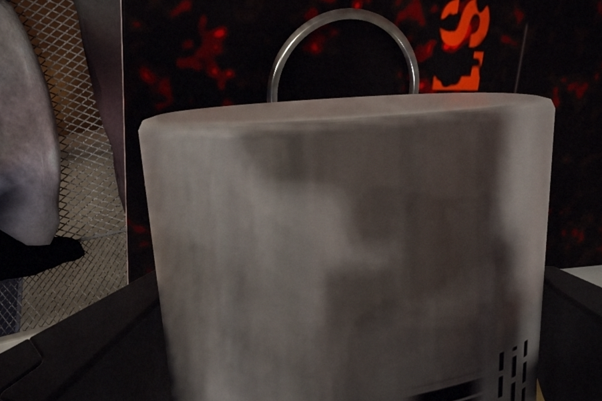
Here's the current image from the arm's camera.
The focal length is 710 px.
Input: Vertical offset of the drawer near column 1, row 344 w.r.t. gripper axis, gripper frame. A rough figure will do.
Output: The drawer near column 1, row 344 is 0.20 m down.
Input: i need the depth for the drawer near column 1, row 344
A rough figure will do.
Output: Roughly 0.48 m from the viewpoint.
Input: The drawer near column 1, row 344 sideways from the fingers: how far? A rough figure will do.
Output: Should be 0.22 m left.
